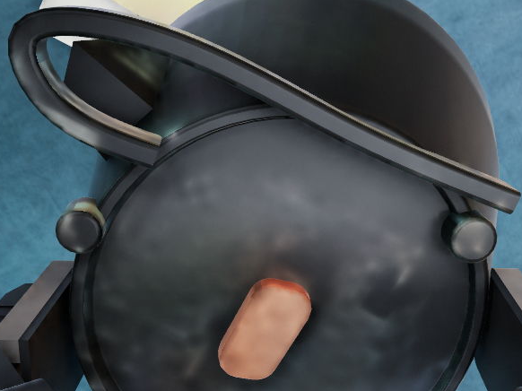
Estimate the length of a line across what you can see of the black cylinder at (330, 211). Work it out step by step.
True span ≈ 7.7 cm
Edges: (68, 250), (511, 185)
Apparent span = √((511 - 68)² + (250 - 185)²) = 448 px
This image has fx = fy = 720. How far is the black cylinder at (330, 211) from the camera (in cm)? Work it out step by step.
Depth = focal length · true span / apparent span = 720 · 7.7 / 448 = 12.4 cm
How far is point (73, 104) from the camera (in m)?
0.116
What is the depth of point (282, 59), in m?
0.134
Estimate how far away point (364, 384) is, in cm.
14.3
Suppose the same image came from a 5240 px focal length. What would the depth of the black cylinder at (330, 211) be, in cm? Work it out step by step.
Depth = focal length · true span / apparent span = 5240 · 7.7 / 448 = 90.1 cm
